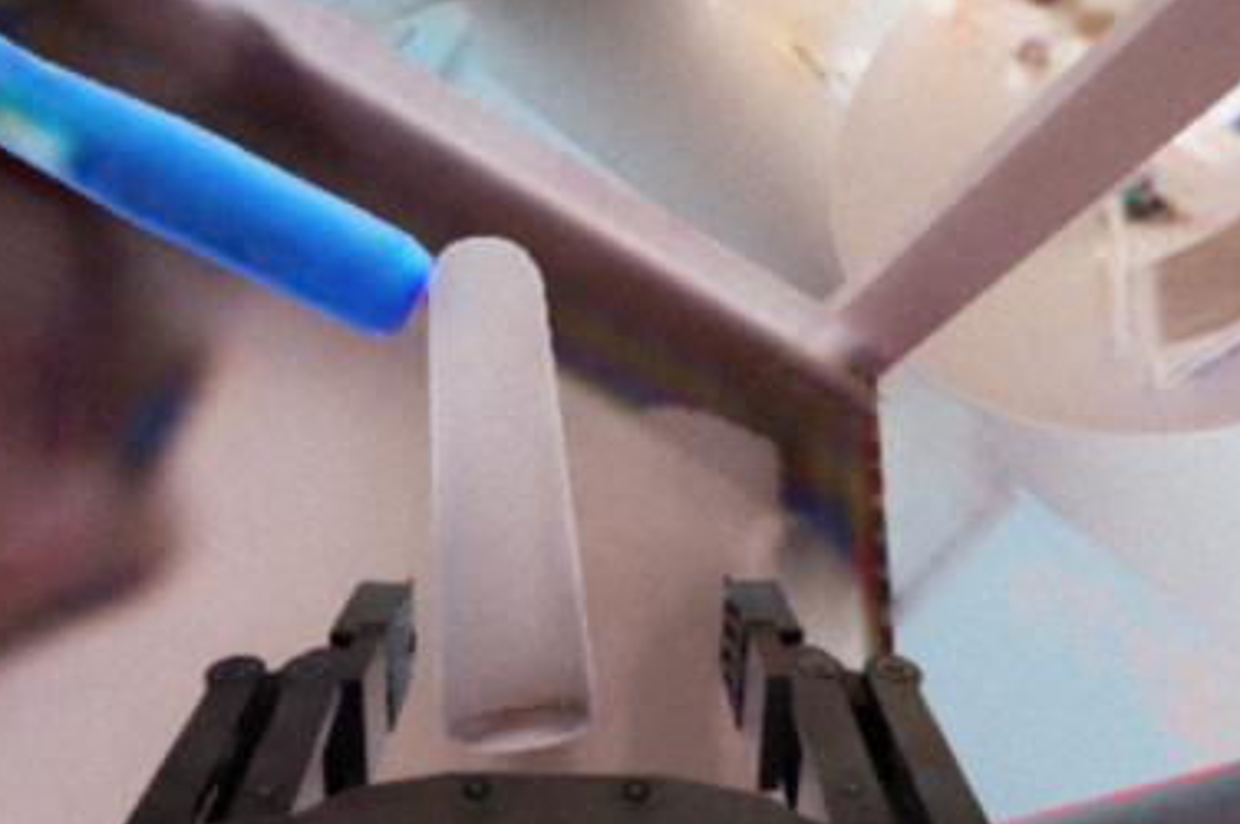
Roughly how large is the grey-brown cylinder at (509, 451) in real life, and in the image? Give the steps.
Real size ≈ 13.2 cm
Endpoints: (505, 240), (515, 750)
Size in pixels = √((515 − 505)² + (750 − 240)²) = 510 px
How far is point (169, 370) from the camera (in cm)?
21.0
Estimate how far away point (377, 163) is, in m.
0.285
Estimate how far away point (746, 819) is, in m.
0.085
